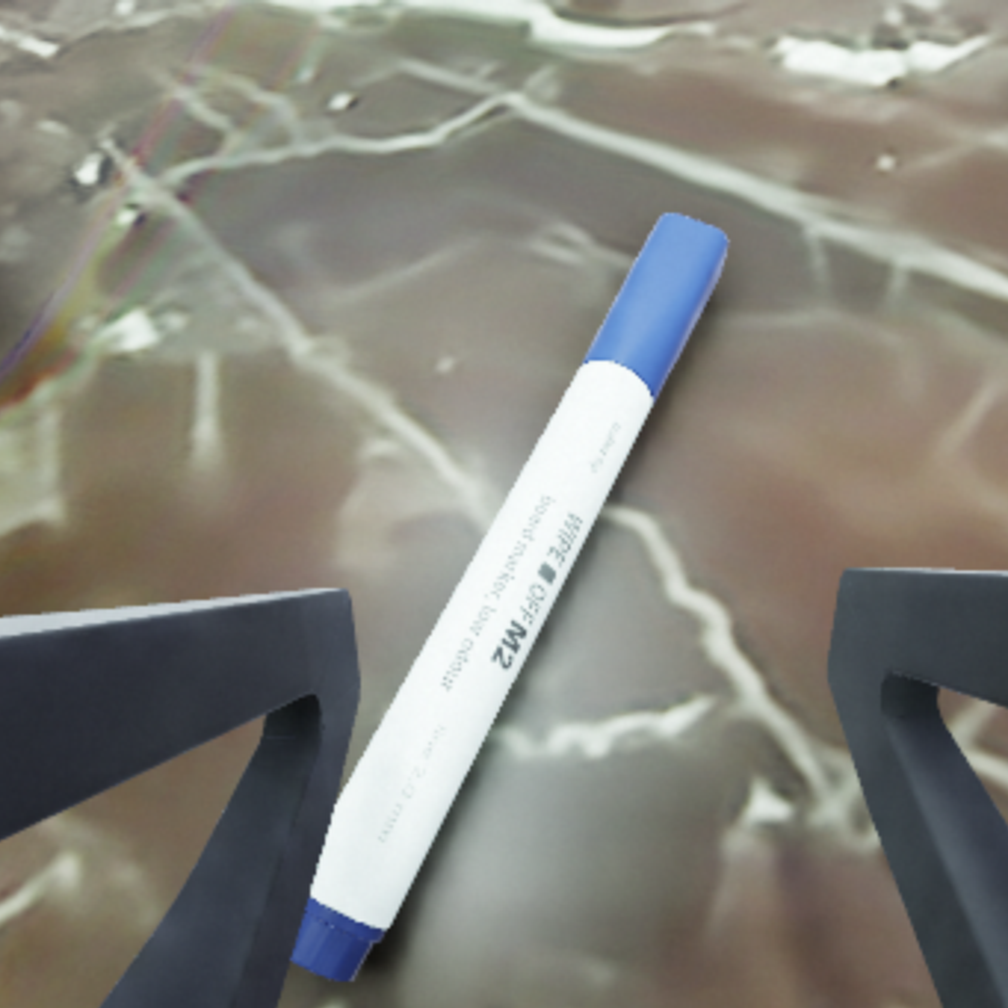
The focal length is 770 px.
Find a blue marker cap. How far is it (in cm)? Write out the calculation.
Position in the image: (675, 243)
Edge pixels: (623, 286), (694, 322)
Span in the image = sqrt((694 - 623)^2 + (322 - 286)^2) = 80 px
True span: about 1.5 cm
Distance from the camera = focal length * true span / span in the image = 770 * 1.5 / 80 = 14.4 cm
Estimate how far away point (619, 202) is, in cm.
17.8
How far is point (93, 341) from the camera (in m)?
0.160
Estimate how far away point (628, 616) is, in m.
0.140
